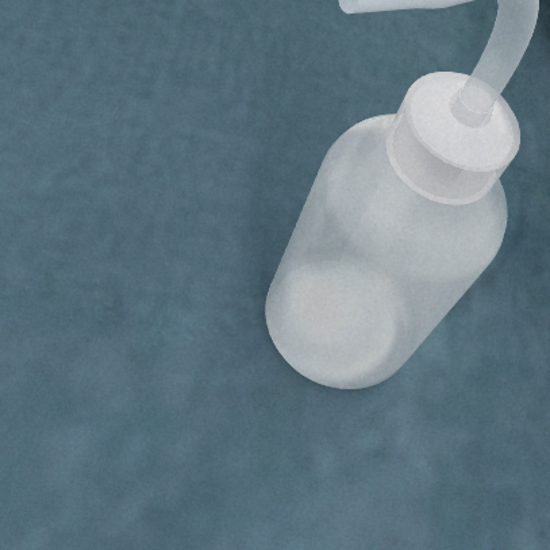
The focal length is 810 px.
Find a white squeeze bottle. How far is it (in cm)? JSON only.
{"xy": [338, 308], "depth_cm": 21.1}
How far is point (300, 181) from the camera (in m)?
0.290
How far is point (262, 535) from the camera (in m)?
0.227
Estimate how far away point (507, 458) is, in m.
0.263
